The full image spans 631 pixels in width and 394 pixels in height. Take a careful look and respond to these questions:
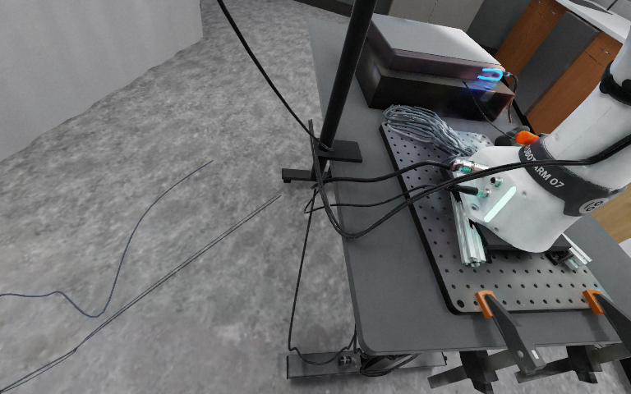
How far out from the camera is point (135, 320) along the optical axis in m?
1.01

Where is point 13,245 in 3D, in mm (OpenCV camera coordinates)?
(-1196, 194, 1093)

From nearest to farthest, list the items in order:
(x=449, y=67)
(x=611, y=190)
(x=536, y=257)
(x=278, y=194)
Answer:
(x=611, y=190) < (x=536, y=257) < (x=449, y=67) < (x=278, y=194)

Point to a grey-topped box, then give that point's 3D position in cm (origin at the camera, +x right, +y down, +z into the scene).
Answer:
[406,39], at (24.3, -42.0, 73.7)

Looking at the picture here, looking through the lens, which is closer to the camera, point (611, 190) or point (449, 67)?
point (611, 190)

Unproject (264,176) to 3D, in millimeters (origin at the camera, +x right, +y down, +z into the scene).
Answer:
(-299, -117, 1605)

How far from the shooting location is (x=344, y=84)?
0.46 metres

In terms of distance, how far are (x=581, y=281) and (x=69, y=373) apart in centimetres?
136.8

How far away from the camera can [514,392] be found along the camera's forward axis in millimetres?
1101

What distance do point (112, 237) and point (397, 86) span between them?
1277 millimetres

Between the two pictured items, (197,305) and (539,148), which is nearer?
(539,148)

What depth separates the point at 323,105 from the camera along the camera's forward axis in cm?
70.4

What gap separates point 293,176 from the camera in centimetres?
153.3

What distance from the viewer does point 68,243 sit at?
44.90 inches

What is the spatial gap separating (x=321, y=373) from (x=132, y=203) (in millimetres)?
1132

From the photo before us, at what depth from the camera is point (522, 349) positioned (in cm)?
34.8

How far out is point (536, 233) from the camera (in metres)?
0.43

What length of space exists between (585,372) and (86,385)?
1.27 meters
